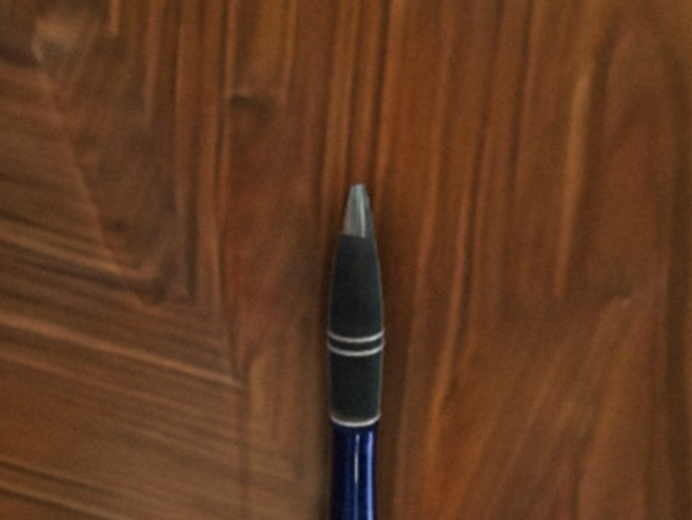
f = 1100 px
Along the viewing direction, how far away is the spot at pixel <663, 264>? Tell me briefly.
Somewhere near 251 millimetres.
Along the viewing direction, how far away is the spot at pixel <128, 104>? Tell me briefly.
Somewhere near 246 millimetres.
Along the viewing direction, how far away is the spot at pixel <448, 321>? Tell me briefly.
Somewhere near 252 millimetres.
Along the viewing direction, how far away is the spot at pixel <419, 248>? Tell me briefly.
Somewhere near 250 millimetres.
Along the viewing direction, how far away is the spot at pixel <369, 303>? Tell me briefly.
Somewhere near 239 millimetres.
